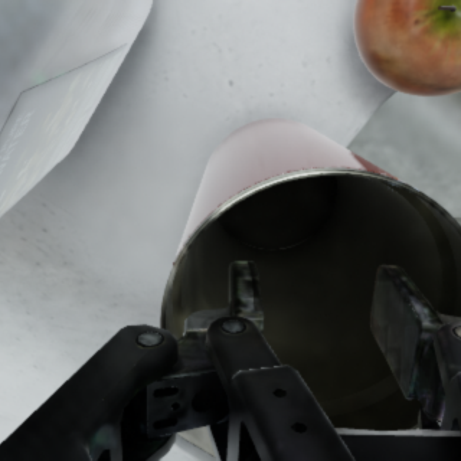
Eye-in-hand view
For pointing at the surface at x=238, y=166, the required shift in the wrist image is up.
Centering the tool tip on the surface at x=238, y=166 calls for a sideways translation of 22 mm left.
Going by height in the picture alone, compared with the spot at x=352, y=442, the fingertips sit higher.
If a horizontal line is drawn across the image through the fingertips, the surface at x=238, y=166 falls above it.
